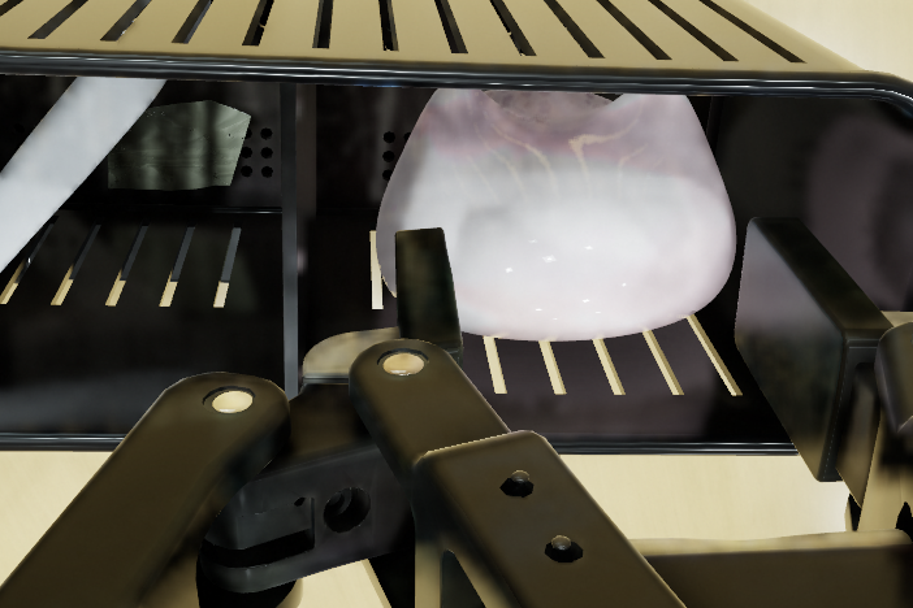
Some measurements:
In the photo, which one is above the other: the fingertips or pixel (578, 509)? the fingertips
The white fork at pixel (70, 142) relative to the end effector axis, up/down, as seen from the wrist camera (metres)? 0.006 up
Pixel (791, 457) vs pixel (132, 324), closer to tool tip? pixel (132, 324)
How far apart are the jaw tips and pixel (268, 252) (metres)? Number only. 0.087
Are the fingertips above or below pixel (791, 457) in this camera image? above
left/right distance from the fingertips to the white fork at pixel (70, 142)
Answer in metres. 0.087 left
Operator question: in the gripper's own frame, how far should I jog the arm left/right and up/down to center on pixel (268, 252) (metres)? 0.054 left; 0.025 down
